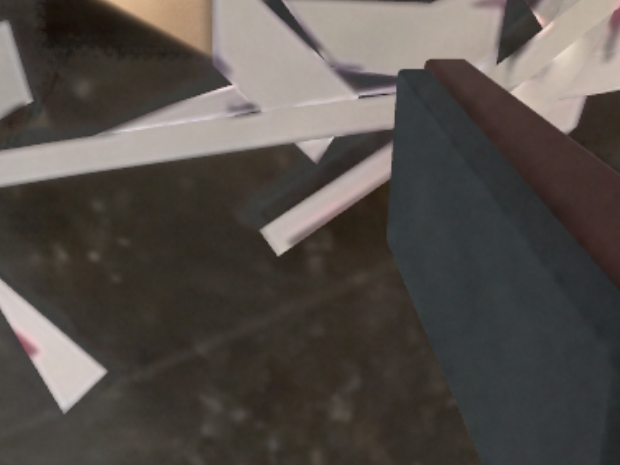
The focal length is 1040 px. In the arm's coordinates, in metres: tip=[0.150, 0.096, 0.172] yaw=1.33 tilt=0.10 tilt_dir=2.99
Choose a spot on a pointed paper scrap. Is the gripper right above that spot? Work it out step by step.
Pointed paper scrap: at (30, 327)
Where the gripper would land: (194, 44)
Error right in the picture ≈ -0.033 m
Error up in the picture ≈ -0.058 m
Picture right, in the arm's axes = (cos(yaw), sin(yaw)) = (cos(1.33), sin(1.33)) = (0.238, 0.971)
Picture up, in the arm's axes = (-sin(yaw), cos(yaw)) = (-0.971, 0.238)
Move = error right × picture right + error up × picture up = -0.033 × (0.238, 0.971) + (-0.058) × (-0.971, 0.238) = (0.048, -0.046) m
Target = tip + move = (0.150, 0.096) + (0.048, -0.046) = (0.198, 0.050) m
Length of the move = √(0.048² + (-0.046)²) = 0.066 m
Lined up (within 0.02 m)? 0.066 ≥ 0.02, so no
